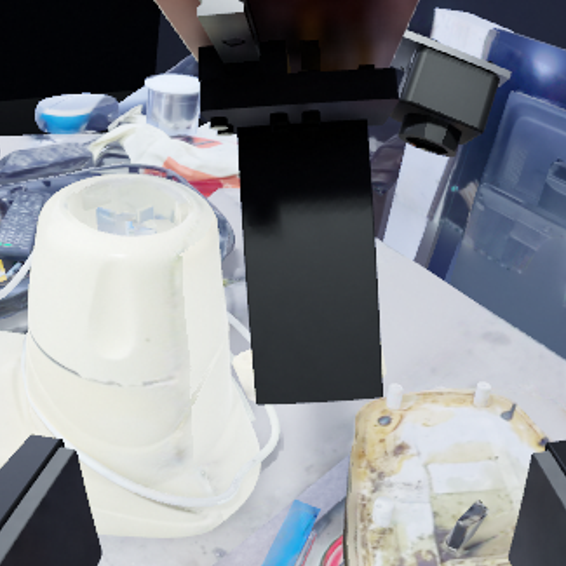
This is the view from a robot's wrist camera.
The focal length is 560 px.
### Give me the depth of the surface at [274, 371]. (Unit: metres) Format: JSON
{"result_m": 0.124}

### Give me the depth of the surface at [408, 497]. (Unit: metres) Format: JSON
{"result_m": 0.455}

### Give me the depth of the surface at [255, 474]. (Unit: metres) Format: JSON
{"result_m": 0.492}

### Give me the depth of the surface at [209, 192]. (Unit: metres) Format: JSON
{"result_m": 0.987}

